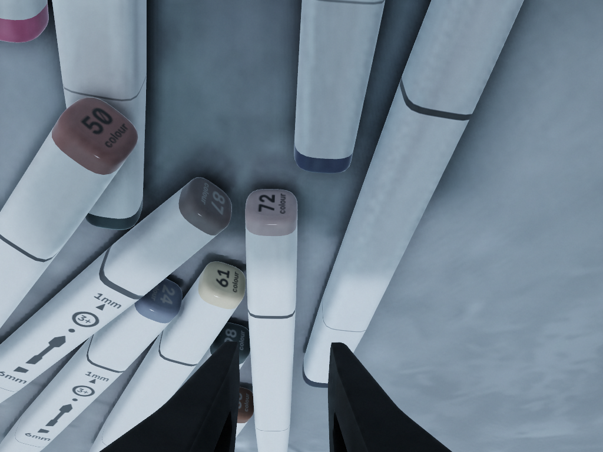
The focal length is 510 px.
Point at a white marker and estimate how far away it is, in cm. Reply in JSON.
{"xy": [70, 379], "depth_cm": 17.4}
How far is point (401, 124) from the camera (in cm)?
10.5
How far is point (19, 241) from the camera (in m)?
0.109
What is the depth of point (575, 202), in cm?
13.7
